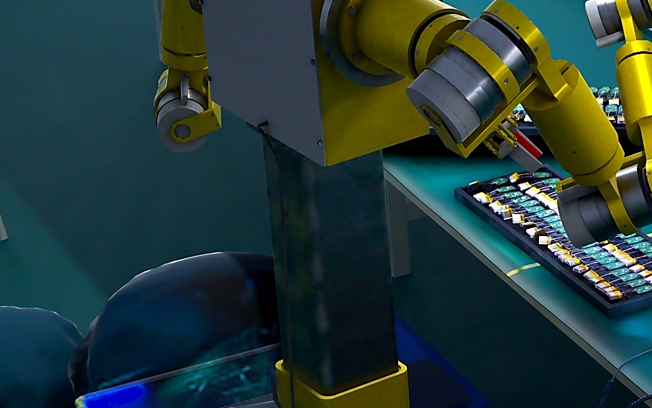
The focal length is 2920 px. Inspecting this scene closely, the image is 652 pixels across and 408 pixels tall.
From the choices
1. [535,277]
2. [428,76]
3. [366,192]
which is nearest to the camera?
[428,76]

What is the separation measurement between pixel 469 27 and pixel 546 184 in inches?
38.93

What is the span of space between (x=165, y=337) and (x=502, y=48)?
1.856m

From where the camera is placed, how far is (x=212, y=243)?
6.345 m

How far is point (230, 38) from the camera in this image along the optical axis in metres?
3.885

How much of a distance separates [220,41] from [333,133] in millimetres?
259

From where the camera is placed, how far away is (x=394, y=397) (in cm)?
404.4

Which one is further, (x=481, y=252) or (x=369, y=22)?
(x=481, y=252)

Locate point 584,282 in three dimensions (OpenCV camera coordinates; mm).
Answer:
(369, 113, 4173)

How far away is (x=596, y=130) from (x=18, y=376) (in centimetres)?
214.8

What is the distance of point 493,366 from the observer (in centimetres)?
573.6

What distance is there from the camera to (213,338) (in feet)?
17.109

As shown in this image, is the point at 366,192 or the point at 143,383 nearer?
the point at 366,192

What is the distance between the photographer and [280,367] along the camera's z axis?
13.387 feet

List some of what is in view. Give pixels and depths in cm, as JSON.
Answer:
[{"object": "green circuit board", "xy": [648, 288], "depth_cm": 411.3}]

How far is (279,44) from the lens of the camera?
3767 mm

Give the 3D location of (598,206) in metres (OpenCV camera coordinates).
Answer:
(0.345, 0.003, 3.710)

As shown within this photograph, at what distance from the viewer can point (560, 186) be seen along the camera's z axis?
148.62 inches
